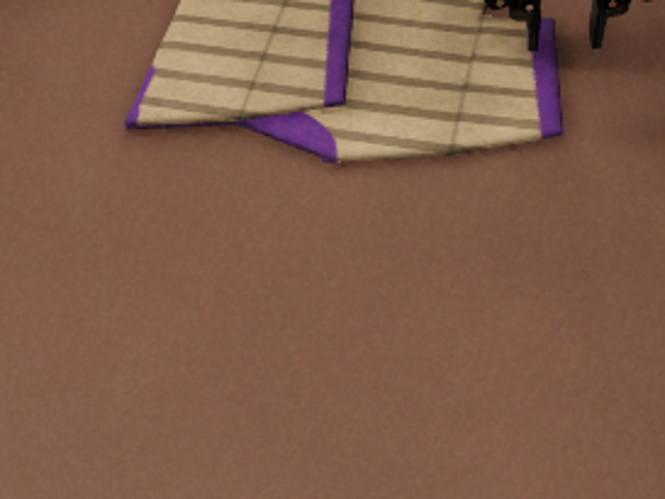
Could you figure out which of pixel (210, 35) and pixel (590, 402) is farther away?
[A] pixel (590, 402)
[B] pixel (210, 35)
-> [B] pixel (210, 35)
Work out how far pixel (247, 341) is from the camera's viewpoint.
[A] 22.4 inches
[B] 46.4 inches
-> [A] 22.4 inches
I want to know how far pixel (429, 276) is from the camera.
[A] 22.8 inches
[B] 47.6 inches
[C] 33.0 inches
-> [A] 22.8 inches
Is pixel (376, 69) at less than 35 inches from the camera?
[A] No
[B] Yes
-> [B] Yes
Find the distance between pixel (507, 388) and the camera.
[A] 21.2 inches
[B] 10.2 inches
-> [A] 21.2 inches
